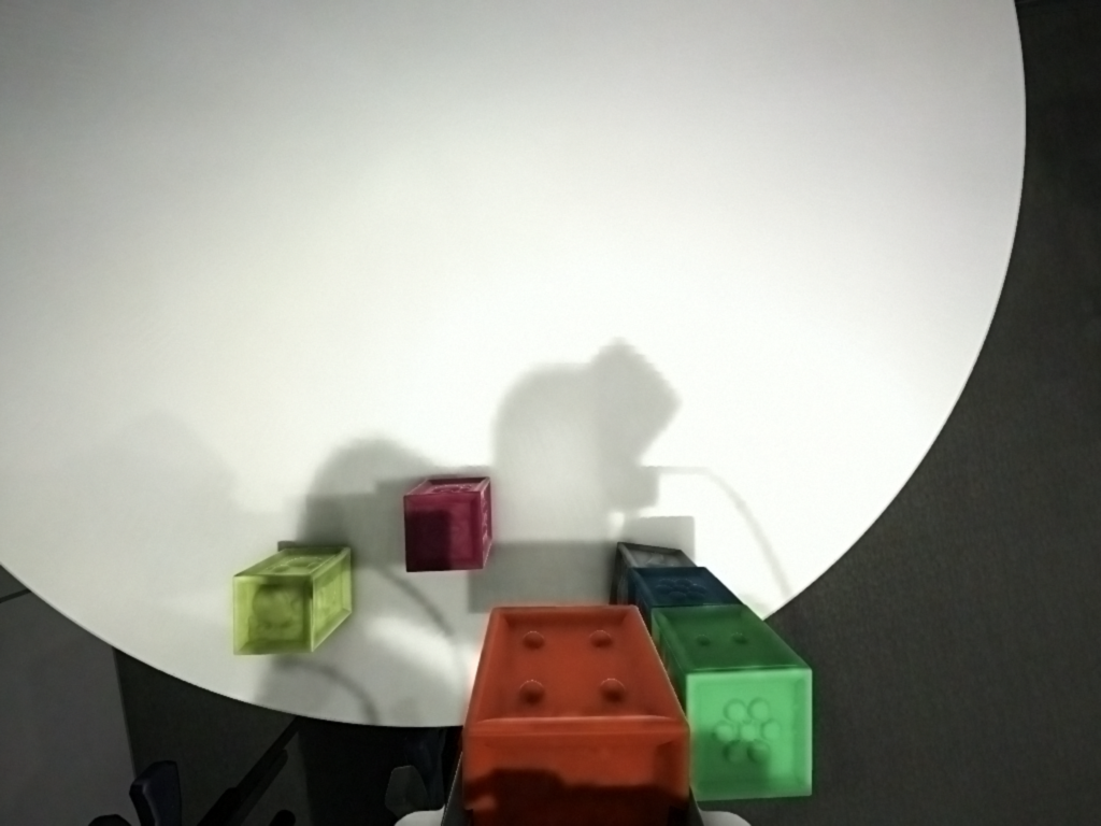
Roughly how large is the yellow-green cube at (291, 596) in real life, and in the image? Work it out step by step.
Actual size ~ 7.9 cm
Edge pixels: (291, 548), (292, 652)
Size in pixels = sqrt((292 - 291)**2 + (652 - 548)**2) = 104 px
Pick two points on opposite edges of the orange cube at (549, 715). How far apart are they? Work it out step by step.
Actual size ~ 5.3 cm
Edge pixels: (465, 715), (684, 715)
Size in pixels = 684 - 465 = 219 px
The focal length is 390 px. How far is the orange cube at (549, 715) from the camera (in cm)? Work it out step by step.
Distance = focal length * actual size / size in pixels = 390 * 5.3 / 219 = 9.4 cm
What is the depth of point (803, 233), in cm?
32.2
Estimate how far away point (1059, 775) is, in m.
1.092
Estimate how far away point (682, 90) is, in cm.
32.0
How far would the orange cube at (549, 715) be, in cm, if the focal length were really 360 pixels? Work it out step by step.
Distance = focal length * actual size / size in pixels = 360 * 5.3 / 219 = 8.7 cm
